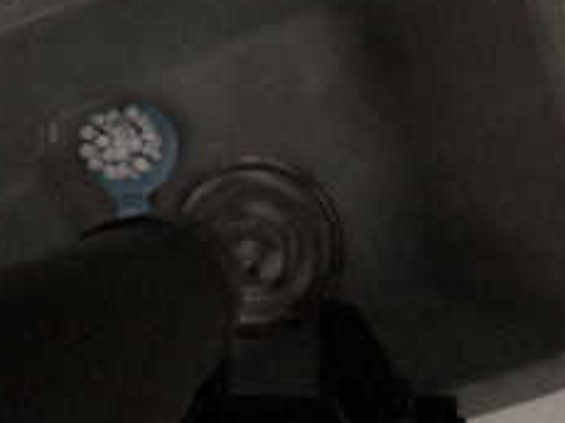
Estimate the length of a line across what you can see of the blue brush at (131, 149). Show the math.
Physical size ≈ 4.0 cm
Endpoints: (111, 108), (152, 191)
Apparent size = √((152 - 111)² + (191 - 108)²) = 93 px
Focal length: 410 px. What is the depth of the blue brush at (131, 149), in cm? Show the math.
Depth = focal length · physical size / apparent size = 410 · 4.0 / 93 = 17.6 cm
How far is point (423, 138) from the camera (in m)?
0.20
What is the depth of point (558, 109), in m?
0.13
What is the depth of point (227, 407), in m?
0.08
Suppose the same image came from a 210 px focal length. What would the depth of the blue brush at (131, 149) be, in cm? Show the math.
Depth = focal length · physical size / apparent size = 210 · 4.0 / 93 = 9.0 cm
